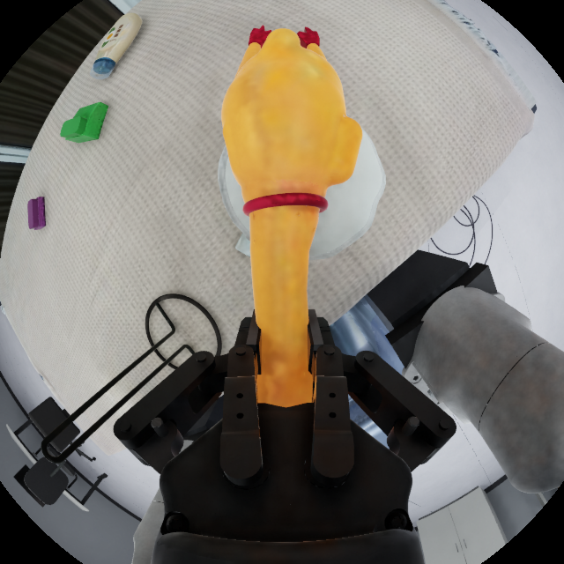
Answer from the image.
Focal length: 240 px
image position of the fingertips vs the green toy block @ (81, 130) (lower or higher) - lower
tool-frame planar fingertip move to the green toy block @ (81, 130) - 31.4 cm left, 20.8 cm up
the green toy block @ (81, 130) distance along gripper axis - 17.9 cm
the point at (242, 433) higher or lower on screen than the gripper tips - lower
